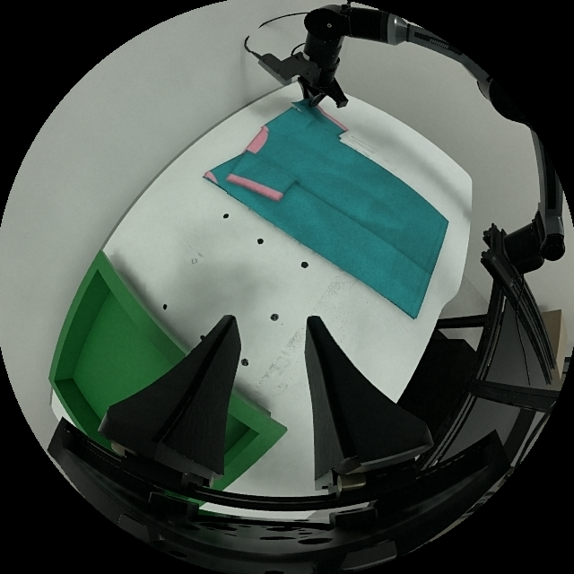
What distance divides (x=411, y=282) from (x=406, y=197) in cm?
16.7

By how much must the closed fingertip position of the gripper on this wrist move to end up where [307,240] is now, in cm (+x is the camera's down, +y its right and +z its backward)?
(-8.5, 3.5, -17.5)

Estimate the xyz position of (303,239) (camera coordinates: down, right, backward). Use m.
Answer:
(-0.066, 0.023, -0.272)

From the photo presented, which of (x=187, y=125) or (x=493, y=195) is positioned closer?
(x=187, y=125)

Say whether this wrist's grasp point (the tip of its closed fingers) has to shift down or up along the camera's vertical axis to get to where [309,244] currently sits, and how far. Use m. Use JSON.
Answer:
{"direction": "up", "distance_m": 0.080}

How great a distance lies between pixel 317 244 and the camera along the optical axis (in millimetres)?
272

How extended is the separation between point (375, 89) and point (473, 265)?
1.25 m

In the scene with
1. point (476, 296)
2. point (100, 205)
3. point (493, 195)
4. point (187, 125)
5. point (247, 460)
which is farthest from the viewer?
point (476, 296)

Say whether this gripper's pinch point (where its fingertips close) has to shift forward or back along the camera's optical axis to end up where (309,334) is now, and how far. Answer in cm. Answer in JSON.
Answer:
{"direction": "back", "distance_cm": 1.7}

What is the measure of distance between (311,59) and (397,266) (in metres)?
0.37

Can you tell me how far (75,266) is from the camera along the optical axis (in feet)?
0.74

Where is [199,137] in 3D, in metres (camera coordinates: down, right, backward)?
(-0.329, -0.192, -0.330)

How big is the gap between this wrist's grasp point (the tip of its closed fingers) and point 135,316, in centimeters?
20.2

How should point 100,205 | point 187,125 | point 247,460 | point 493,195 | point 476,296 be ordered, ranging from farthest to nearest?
point 476,296 → point 493,195 → point 187,125 → point 100,205 → point 247,460

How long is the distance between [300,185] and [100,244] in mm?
393

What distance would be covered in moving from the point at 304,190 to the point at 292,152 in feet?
0.32

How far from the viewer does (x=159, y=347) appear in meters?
0.19

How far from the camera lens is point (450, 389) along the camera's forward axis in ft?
1.48

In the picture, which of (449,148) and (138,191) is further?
(449,148)

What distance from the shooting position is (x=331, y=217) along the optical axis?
0.28 meters

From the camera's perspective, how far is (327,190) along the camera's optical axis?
0.29 metres

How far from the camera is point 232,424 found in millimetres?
225

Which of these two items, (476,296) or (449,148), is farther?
(476,296)

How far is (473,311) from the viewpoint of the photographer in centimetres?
105.9

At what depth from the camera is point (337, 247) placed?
0.27 m

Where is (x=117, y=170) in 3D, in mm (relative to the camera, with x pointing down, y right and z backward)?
(-198, -289, -215)

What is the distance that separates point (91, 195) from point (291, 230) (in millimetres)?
347
